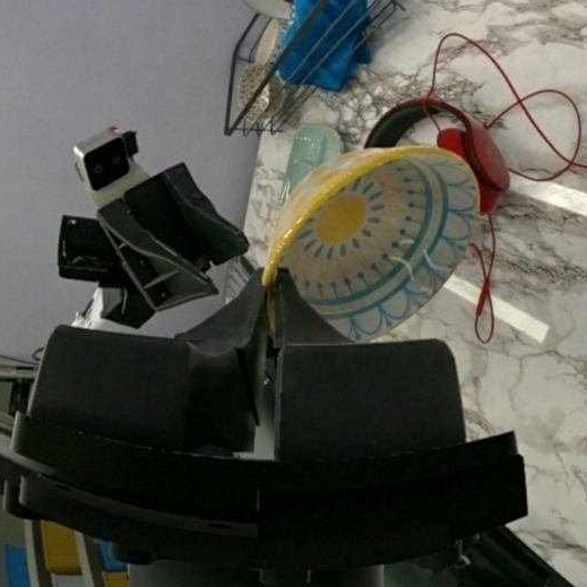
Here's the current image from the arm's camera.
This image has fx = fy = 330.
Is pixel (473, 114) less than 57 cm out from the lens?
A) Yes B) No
A
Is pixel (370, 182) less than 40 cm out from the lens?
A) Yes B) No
A
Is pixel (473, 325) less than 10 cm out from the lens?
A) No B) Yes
A
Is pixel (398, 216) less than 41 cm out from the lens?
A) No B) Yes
B
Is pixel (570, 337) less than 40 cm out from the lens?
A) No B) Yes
B
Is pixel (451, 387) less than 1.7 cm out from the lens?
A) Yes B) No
B
